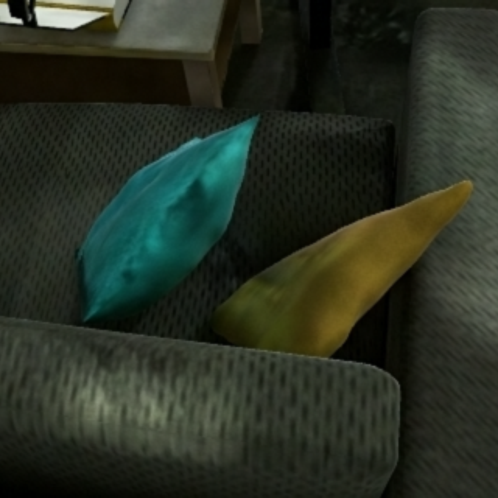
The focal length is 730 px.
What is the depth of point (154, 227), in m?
0.799
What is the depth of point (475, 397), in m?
0.702
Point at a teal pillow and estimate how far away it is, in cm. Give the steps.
Location: (134, 240)
Edges: (82, 319), (248, 120)
Size in pixels = sqrt((248 - 82)**2 + (319 - 120)**2) = 259 px
Physical size ~ 28.4 cm
Depth = focal length * physical size / size in pixels = 730 * 28.4 / 259 = 80.0 cm
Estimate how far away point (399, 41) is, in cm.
184.2
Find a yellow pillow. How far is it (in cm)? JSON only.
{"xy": [361, 260], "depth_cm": 71.6}
